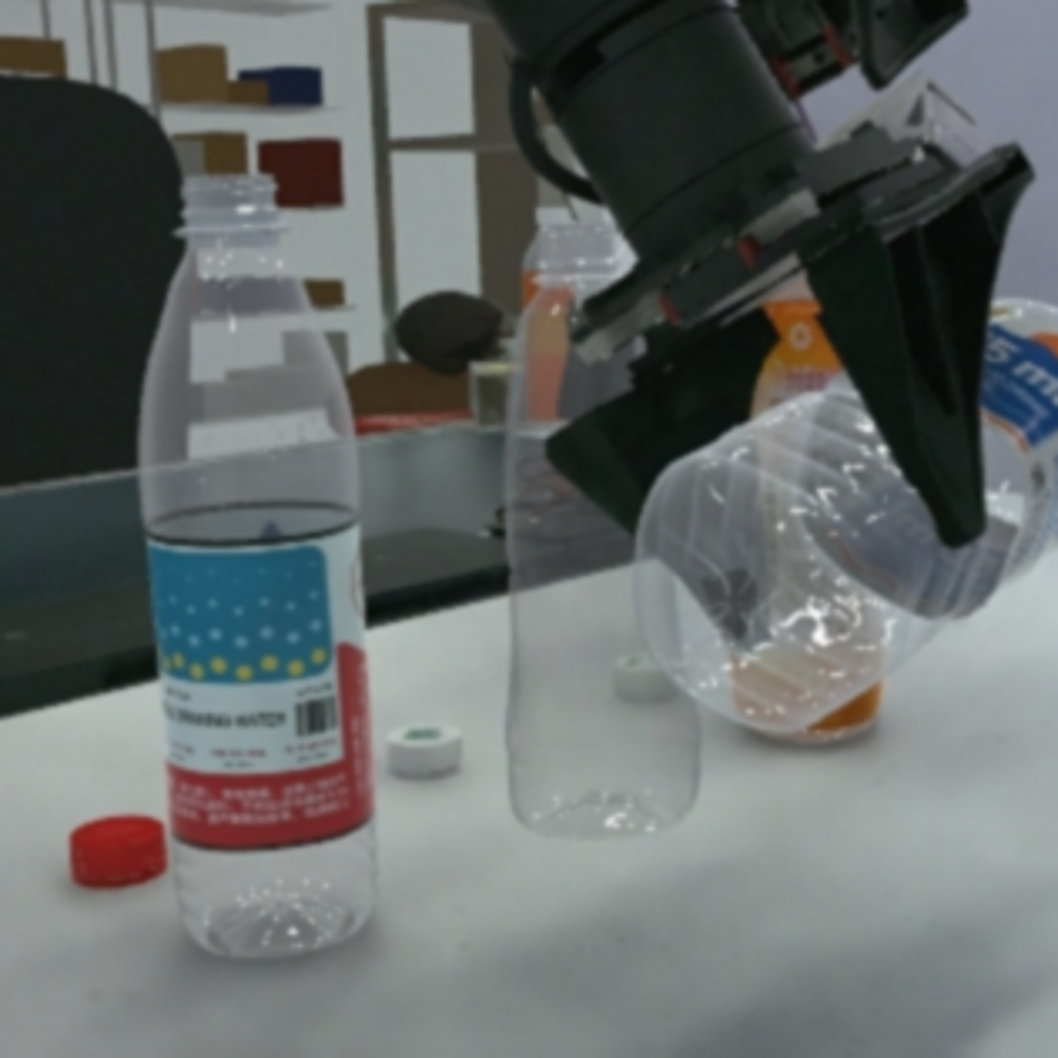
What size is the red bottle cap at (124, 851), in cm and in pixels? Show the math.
Physical span ~ 3.1 cm
Endpoints: (71, 858), (166, 846)
Span in pixels = sqrt((166 - 71)**2 + (858 - 846)**2) = 96 px
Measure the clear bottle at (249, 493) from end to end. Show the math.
Physical span ~ 22.4 cm
Endpoints: (225, 174), (285, 953)
Span in pixels = sqrt((285 - 225)**2 + (953 - 174)**2) = 781 px
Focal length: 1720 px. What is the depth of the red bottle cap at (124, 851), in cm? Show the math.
Distance = focal length * physical span / span in pixels = 1720 * 3.1 / 96 = 55.5 cm
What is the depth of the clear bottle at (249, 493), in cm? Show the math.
Distance = focal length * physical span / span in pixels = 1720 * 22.4 / 781 = 49.3 cm
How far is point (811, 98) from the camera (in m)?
1.381
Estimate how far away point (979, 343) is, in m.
0.437
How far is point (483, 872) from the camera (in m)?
0.571
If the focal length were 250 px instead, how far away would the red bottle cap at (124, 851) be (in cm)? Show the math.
Distance = focal length * physical span / span in pixels = 250 * 3.1 / 96 = 8.1 cm
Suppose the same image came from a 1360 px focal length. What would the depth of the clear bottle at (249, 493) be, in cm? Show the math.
Distance = focal length * physical span / span in pixels = 1360 * 22.4 / 781 = 39.0 cm
